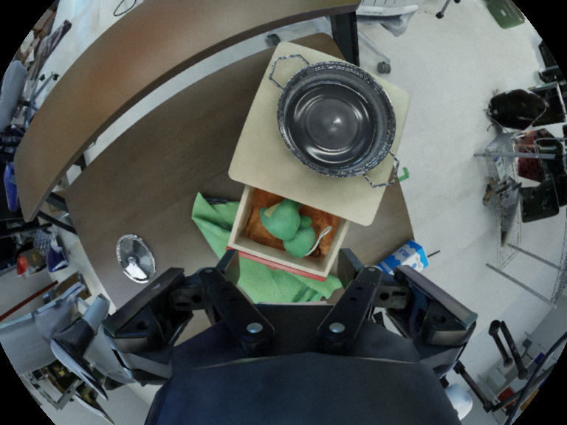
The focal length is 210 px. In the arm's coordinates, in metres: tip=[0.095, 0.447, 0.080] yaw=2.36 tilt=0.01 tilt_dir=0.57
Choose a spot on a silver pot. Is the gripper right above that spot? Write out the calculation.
Silver pot: pixel (345, 106)
Where the gripper would land: (287, 237)
Error right in the picture ~ 0.055 m
Error up in the picture ~ 0.128 m
Picture right, in the arm's axes = (cos(yaw), sin(yaw)) = (cos(2.36), sin(2.36)) = (-0.710, 0.704)
Picture up, in the arm's axes = (-sin(yaw), cos(yaw)) = (-0.704, -0.710)
Move = error right * picture right + error up * picture up = 0.055 * (-0.710, 0.704) + 0.128 * (-0.704, -0.710) = (-0.129, -0.052) m
New position = tip + move = (0.095, 0.447) + (-0.129, -0.052) = (-0.034, 0.395) m
Length of the move = sqrt((-0.129)**2 + (-0.052)**2) = 0.139 m
Lined up (within 0.02 m)? 0.139 >= 0.02, so no
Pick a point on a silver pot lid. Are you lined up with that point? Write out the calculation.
Silver pot lid: pixel (135, 254)
Where the gripper would land: (287, 237)
Error right in the picture ~ -0.275 m
Error up in the picture ~ -0.071 m
Picture right, in the arm's axes = (cos(yaw), sin(yaw)) = (cos(2.36), sin(2.36)) = (-0.710, 0.704)
Picture up, in the arm's axes = (-sin(yaw), cos(yaw)) = (-0.704, -0.710)
Move = error right * picture right + error up * picture up = -0.275 * (-0.710, 0.704) + (-0.071) * (-0.704, -0.710) = (0.245, -0.143) m
New position = tip + move = (0.095, 0.447) + (0.245, -0.143) = (0.340, 0.304) m
Length of the move = sqrt(0.245**2 + (-0.143)**2) = 0.284 m
Lined up (within 0.02 m)? 0.284 >= 0.02, so no
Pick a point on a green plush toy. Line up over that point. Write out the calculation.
Green plush toy: pixel (302, 241)
Where the gripper would land: (287, 237)
Error right in the picture ~ 0.016 m
Error up in the picture ~ -0.006 m
Picture right, in the arm's axes = (cos(yaw), sin(yaw)) = (cos(2.36), sin(2.36)) = (-0.710, 0.704)
Picture up, in the arm's axes = (-sin(yaw), cos(yaw)) = (-0.704, -0.710)
Move = error right * picture right + error up * picture up = 0.016 * (-0.710, 0.704) + (-0.006) * (-0.704, -0.710) = (-0.007, 0.016) m
New position = tip + move = (0.095, 0.447) + (-0.007, 0.016) = (0.088, 0.463) m
Length of the move = sqrt((-0.007)**2 + 0.016**2) = 0.017 m
Lined up before moving (within 0.02 m)? 0.017 < 0.02, so yes
